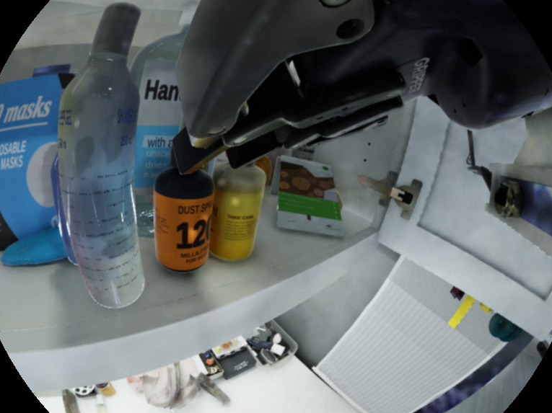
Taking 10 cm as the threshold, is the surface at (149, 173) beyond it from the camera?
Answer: Yes
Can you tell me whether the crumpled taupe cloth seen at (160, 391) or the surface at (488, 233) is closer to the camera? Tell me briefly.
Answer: Should be the surface at (488, 233).
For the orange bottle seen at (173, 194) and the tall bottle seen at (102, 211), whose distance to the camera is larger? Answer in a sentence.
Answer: The orange bottle is further away.
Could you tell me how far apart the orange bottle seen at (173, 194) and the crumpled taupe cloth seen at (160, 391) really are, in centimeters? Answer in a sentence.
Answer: They're about 46.1 cm apart.
